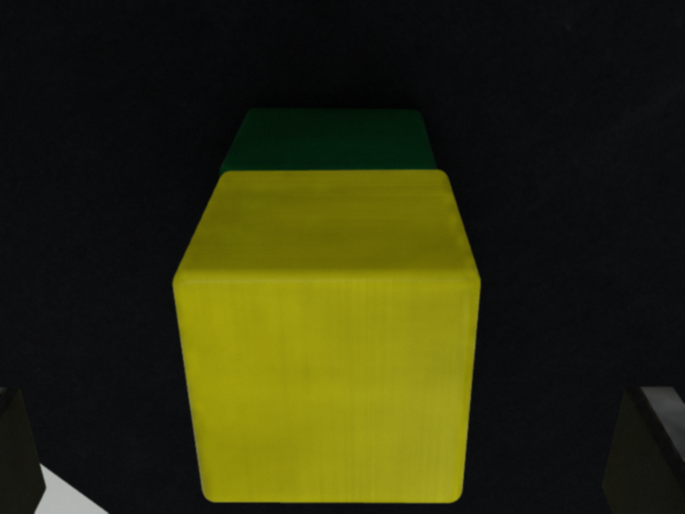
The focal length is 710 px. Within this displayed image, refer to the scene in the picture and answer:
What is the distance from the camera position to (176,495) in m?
0.270

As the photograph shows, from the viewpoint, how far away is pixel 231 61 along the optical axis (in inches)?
7.62

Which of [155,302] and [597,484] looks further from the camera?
[597,484]

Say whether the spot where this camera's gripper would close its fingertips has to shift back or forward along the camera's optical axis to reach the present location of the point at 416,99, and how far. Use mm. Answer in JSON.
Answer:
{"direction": "forward", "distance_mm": 76}

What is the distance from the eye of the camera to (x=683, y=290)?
225 millimetres

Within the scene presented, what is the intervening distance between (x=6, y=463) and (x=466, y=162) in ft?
0.482

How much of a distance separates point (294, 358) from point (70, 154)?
123 millimetres

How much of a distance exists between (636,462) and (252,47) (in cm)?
14.2

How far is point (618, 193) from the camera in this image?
8.25 inches

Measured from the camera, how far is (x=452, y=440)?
0.126 m

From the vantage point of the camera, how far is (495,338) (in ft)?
0.769

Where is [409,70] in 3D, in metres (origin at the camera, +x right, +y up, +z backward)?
(0.018, 0.051, -0.194)

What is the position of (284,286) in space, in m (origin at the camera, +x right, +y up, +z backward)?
(-0.009, -0.005, -0.112)

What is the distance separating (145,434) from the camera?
10.09 inches

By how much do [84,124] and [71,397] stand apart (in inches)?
3.98

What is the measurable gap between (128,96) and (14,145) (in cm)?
3.8

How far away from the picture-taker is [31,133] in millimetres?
204

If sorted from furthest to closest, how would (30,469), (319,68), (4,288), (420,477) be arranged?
(4,288), (319,68), (420,477), (30,469)

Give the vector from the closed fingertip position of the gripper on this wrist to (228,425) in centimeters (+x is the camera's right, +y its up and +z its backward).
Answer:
(-1.7, -1.0, -0.3)

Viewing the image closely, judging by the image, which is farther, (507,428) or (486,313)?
(507,428)

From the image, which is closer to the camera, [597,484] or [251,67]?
[251,67]

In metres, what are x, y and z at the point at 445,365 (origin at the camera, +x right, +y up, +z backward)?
(0.017, -0.018, -0.119)

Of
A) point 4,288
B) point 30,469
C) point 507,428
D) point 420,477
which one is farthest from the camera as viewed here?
point 507,428

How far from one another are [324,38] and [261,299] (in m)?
0.102

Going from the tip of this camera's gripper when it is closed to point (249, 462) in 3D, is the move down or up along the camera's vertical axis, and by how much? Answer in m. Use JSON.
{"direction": "down", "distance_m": 0.018}

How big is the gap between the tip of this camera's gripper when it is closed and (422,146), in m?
0.069

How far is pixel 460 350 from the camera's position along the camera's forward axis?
0.384 ft
